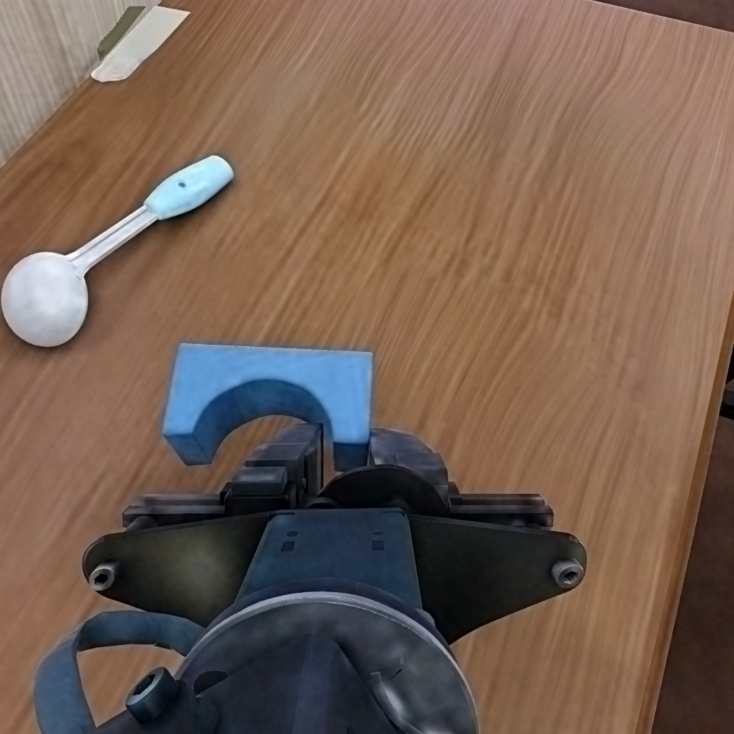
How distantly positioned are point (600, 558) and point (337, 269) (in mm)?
162

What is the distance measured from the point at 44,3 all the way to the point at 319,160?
154mm

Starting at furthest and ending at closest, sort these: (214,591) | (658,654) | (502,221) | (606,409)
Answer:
(502,221) → (606,409) → (658,654) → (214,591)

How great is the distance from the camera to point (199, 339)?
24.9cm

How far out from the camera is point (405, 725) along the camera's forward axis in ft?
0.227

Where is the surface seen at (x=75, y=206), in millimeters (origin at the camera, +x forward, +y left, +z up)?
(282, 144, 79)

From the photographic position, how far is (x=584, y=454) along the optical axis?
226 millimetres

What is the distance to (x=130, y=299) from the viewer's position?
0.258m

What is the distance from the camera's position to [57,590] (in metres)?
0.205

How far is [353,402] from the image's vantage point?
17.1 cm

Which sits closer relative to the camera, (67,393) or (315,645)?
(315,645)

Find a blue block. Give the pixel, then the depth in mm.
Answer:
(204, 383), 175 mm

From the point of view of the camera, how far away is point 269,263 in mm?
267

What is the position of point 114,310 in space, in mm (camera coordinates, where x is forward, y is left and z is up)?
(256, 113, 25)

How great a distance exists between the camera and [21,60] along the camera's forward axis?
11.14 inches

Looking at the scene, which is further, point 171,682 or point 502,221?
point 502,221

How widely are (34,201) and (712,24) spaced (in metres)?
1.679

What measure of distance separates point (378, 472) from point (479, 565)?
0.091ft
